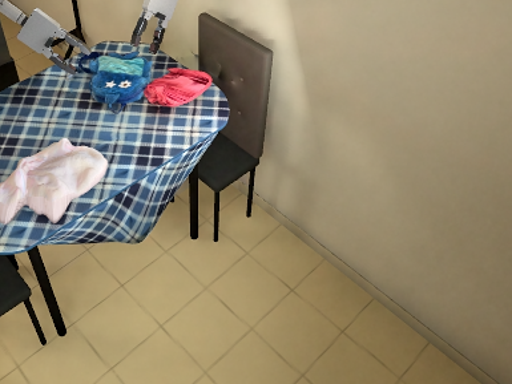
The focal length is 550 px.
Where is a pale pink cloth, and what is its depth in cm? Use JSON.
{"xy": [61, 164], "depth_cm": 205.8}
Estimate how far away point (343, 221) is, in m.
2.578
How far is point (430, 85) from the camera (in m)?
1.869
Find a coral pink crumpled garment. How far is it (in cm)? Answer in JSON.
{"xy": [165, 88], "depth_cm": 236.7}
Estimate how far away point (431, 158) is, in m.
2.010
